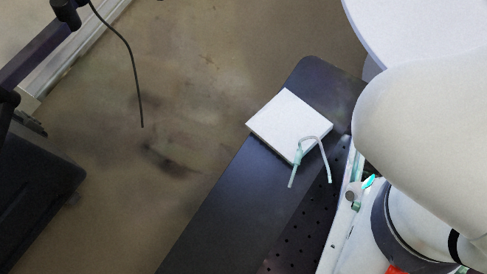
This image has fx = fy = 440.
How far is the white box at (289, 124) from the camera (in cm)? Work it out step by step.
True size ≈ 9.6 cm
Edges: (270, 147), (307, 104)
Size in the image = sqrt((307 - 270)^2 + (147 - 104)^2) = 57 px
Depth = focal length * true size / size in the image = 440 * 9.6 / 57 = 74.1 cm
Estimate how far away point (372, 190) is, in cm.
59.0
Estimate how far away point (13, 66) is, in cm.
59.4
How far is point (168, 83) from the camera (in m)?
1.772
